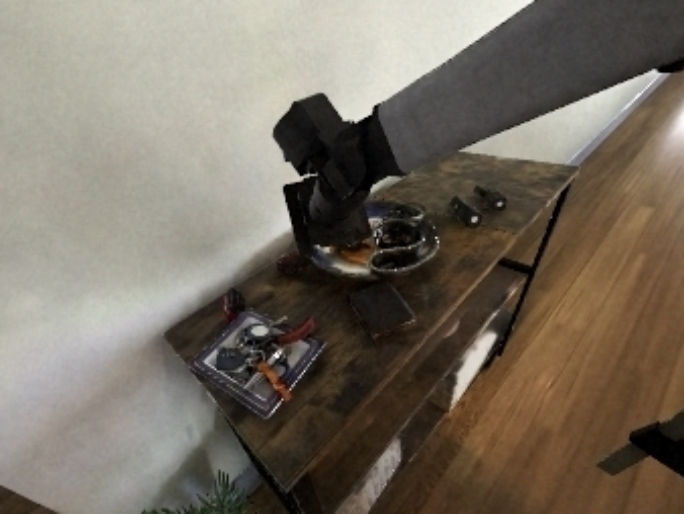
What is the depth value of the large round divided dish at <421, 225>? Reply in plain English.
Depth: 69.8 centimeters.
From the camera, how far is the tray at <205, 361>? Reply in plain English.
The camera is 44.0 centimeters from the tray at <205, 361>.
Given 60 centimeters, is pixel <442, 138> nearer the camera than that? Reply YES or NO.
YES.
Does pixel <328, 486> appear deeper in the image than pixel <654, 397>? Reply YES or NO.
NO.
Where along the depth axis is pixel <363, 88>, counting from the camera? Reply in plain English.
Maybe 72.6 centimeters.
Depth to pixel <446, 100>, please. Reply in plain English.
Roughly 22.6 centimeters from the viewpoint.
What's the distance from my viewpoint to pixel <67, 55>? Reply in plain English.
That's 33.4 centimeters.
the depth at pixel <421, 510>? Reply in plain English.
90.5 centimeters or so.
